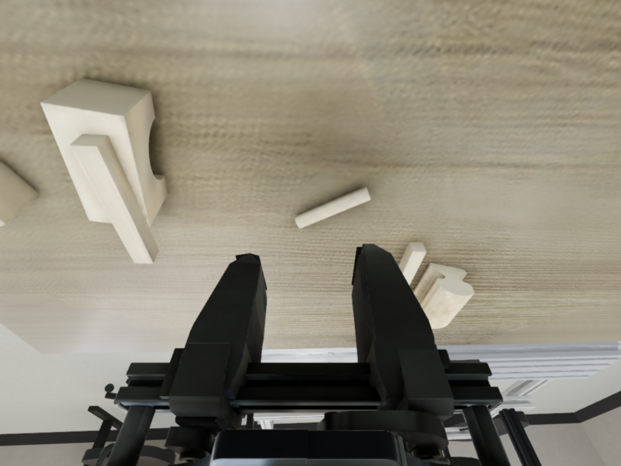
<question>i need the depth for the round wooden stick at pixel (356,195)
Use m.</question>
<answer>0.18 m</answer>
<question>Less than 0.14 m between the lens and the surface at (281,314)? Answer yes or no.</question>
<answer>No</answer>
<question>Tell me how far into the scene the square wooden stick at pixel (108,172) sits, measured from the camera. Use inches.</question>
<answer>5 in</answer>
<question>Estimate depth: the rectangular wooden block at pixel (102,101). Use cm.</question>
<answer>12 cm</answer>
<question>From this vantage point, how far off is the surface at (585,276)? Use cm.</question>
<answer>25 cm</answer>
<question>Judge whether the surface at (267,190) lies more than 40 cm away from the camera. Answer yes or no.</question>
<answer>No</answer>
